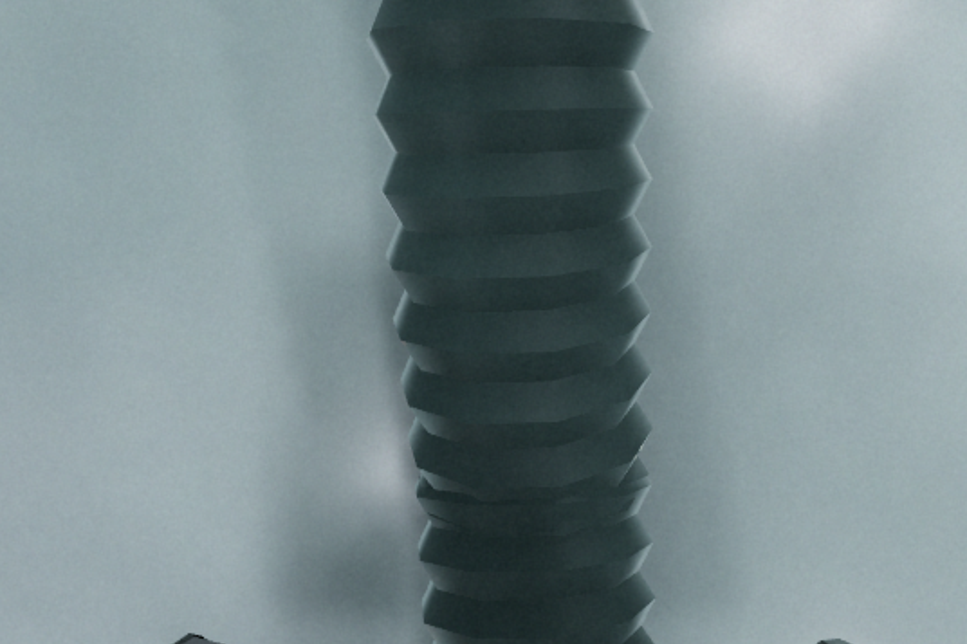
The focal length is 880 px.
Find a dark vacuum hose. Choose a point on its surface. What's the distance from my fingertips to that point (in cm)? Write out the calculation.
Where the fingertips would meet: pixel (509, 632), depth ≈ 11.8 cm
Dark vacuum hose: pixel (500, 119), depth ≈ 9.9 cm
Ahead = object depth - fingertip depth = 9.9 - 11.8 = -1.9 cm
Right of the fingertips ≈ 0.0 cm
Down from the fingertips ≈ -6.2 cm
Straight-line distance = √(ahead² + right² + down²) = √((-1.9)² + 0.0² + (-6.2)²) = 6.5 cm
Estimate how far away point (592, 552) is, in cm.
12.1
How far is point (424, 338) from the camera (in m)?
0.113
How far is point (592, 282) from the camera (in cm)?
10.9
